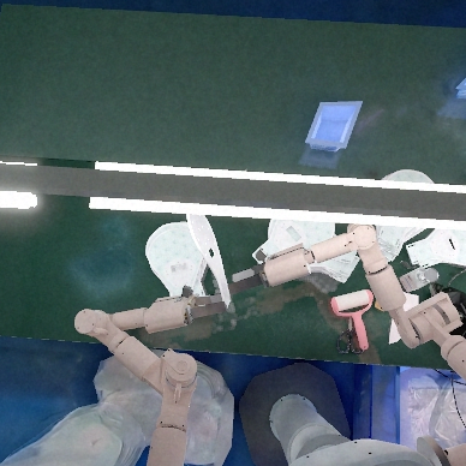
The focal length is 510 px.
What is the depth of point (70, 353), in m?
2.328
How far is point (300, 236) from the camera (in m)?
1.509
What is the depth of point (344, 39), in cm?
185.7
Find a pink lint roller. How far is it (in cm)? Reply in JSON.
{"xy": [359, 327], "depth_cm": 155.3}
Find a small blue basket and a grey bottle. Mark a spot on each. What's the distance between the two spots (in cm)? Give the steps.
Small blue basket: at (327, 137), depth ≈ 175.7 cm
Grey bottle: at (424, 274), depth ≈ 150.1 cm
Offset across the image ≈ 51.3 cm
Depth offset = 175.7 - 150.1 = 25.6 cm
Straight-line distance = √(offset across the image² + depth offset²) = √(51.3² + 25.6²) = 57.3 cm
